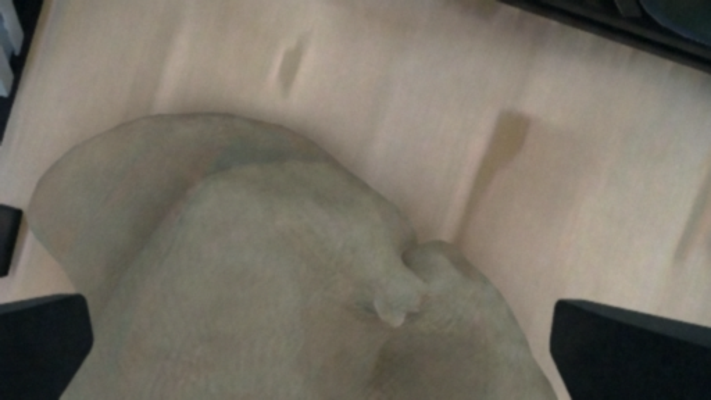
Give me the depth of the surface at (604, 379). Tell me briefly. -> Roughly 63 millimeters.
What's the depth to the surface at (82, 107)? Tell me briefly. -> That's 196 millimeters.
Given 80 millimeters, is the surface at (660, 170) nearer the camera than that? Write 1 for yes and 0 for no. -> 0
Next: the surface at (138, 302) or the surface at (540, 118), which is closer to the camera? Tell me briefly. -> That's the surface at (138, 302).
